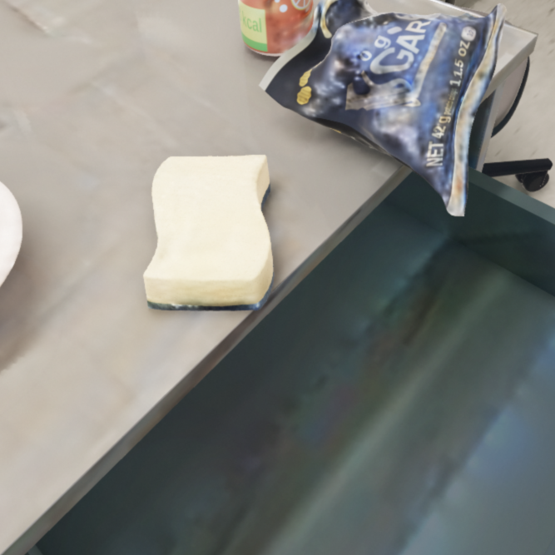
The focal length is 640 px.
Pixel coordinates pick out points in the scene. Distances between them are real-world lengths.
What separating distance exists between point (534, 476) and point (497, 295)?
17.8cm

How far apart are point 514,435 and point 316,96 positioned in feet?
1.135

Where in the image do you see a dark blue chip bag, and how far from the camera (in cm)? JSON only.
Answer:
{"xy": [373, 63], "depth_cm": 40.5}

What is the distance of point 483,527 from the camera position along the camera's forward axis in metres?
0.544

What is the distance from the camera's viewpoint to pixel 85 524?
1.817 ft

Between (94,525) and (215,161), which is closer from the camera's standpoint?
(215,161)

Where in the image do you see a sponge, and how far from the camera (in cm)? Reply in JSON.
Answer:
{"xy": [228, 205], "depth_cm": 40.9}

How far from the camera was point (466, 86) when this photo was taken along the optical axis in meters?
0.418

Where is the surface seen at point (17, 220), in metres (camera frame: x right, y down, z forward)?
(-0.159, -0.035, 0.383)

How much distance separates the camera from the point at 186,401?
61.3 centimetres

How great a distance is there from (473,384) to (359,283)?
0.483 feet

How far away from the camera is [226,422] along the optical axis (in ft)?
1.970

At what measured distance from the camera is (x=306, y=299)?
2.211 feet

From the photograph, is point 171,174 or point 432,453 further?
point 432,453

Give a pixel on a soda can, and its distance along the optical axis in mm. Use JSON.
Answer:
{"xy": [266, 22], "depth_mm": 511}

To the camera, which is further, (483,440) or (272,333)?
(272,333)

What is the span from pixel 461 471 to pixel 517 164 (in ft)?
3.628

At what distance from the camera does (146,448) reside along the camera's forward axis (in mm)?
589

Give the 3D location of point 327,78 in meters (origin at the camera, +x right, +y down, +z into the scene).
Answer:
(0.034, -0.135, 0.422)

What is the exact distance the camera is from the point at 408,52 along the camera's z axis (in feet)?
1.308
